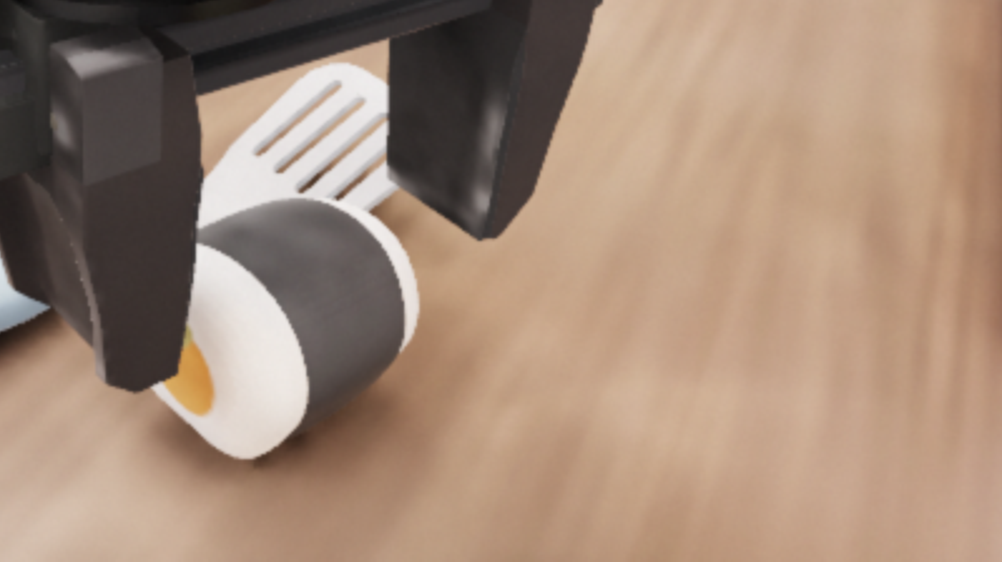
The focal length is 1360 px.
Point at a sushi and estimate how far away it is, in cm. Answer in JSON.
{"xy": [280, 357], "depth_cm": 17.6}
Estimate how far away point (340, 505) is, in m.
0.19
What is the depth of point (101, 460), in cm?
19.2
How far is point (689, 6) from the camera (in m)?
0.35
